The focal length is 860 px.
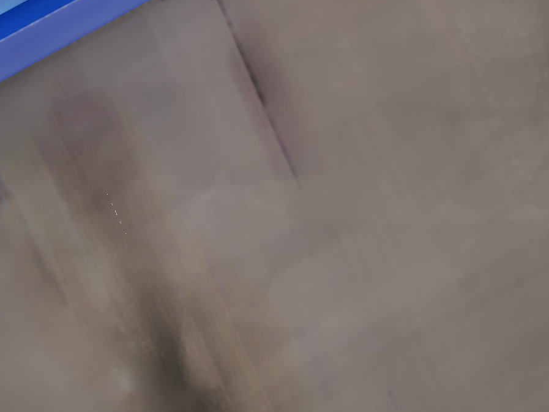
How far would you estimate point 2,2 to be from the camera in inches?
17.51

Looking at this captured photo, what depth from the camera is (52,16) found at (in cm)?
56.9

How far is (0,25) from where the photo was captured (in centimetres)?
47.1

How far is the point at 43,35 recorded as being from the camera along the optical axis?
630 mm

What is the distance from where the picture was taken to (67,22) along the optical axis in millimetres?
632

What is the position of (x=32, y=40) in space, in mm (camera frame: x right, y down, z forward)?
(-173, -119, 620)

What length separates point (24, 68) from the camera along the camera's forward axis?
0.751m

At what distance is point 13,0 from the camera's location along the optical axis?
45.5 cm

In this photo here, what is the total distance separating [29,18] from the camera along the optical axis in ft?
1.559

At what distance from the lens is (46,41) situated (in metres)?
0.666
